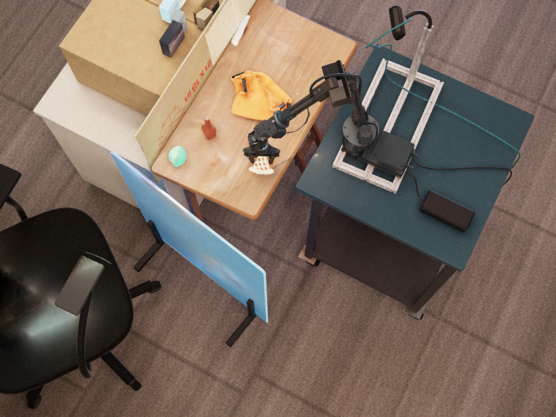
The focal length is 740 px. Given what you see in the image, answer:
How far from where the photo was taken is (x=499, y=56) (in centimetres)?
308.5

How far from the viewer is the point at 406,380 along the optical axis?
264.7 cm

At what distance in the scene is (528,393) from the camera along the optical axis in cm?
263.3

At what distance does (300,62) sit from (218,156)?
1.266ft

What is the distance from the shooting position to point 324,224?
2.684m

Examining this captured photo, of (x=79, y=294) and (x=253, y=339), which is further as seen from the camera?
(x=253, y=339)

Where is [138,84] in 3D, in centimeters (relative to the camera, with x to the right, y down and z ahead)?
(-39.3, -34.9, 207.4)

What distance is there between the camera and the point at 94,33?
2.127 metres

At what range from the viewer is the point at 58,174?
2902 millimetres

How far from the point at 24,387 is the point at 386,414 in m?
1.235

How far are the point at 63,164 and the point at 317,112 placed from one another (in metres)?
1.233

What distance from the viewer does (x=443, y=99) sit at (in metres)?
2.169

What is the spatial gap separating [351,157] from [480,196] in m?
0.378

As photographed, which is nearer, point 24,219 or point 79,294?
point 79,294

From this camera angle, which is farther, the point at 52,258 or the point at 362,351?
the point at 362,351

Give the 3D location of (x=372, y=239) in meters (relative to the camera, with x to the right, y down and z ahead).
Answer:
(0.341, 0.113, 2.665)

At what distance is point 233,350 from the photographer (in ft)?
8.791
